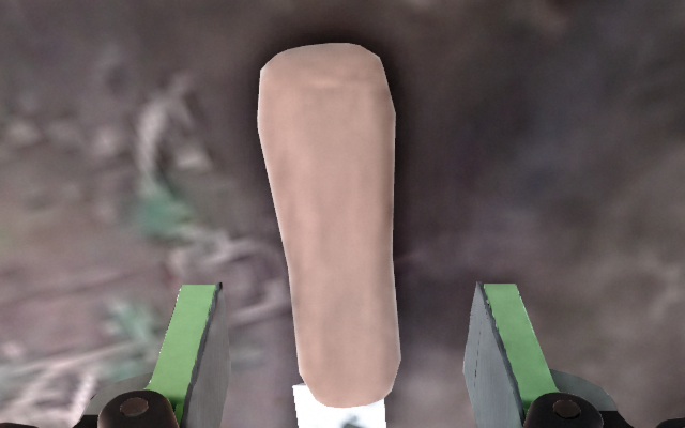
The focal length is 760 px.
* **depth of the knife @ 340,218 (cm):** 16
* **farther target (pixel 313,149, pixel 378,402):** pixel 378,402
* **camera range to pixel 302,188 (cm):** 15
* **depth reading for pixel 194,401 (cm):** 13
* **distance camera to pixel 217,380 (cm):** 16
